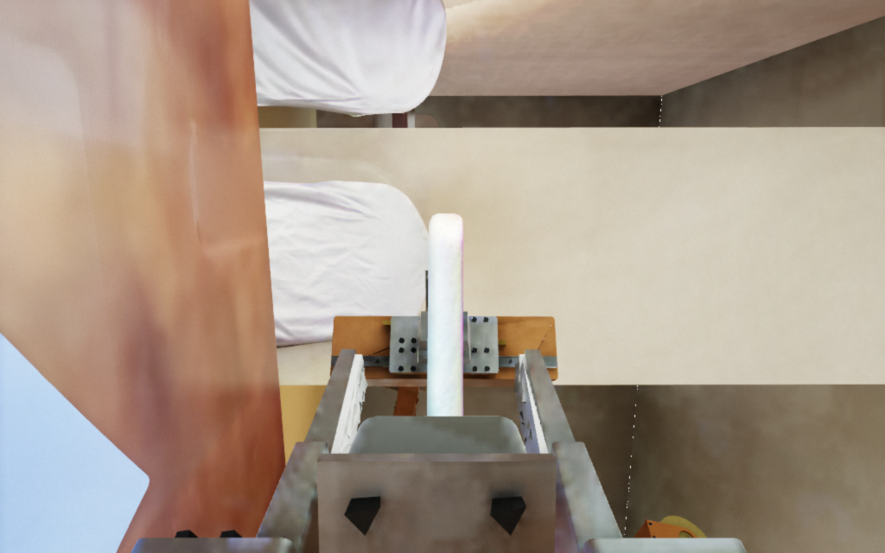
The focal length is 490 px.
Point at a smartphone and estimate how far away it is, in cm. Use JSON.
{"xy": [452, 265], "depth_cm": 14.4}
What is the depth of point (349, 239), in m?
1.19
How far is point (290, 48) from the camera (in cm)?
121.3
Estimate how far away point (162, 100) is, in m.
0.37
